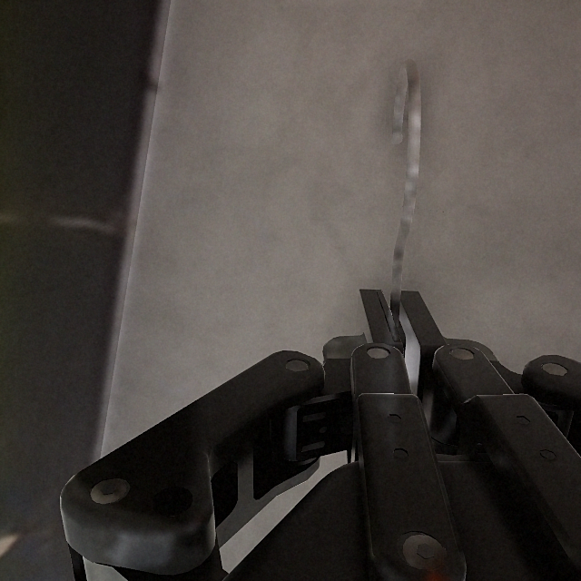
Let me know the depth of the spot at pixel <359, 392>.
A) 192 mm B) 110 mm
B) 110 mm
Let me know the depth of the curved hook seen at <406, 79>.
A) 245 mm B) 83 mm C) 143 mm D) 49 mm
C) 143 mm
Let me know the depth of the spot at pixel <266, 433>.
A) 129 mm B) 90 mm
A) 129 mm
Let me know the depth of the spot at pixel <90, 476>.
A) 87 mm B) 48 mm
A) 87 mm
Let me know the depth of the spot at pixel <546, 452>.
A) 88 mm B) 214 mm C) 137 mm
A) 88 mm
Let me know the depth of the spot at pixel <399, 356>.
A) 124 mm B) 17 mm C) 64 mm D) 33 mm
A) 124 mm
